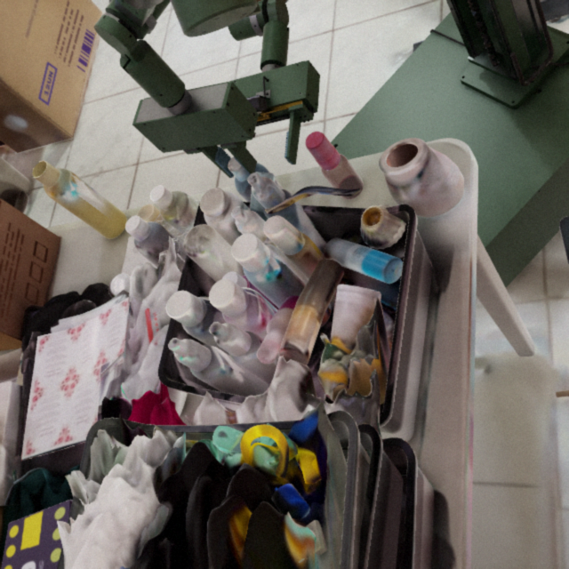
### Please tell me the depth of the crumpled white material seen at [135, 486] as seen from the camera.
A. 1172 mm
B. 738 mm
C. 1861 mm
B.

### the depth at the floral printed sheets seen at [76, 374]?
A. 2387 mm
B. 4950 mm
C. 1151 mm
C.

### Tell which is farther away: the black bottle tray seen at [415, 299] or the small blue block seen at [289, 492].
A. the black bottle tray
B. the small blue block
A.

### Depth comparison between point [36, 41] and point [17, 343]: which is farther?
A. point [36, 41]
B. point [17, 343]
A.

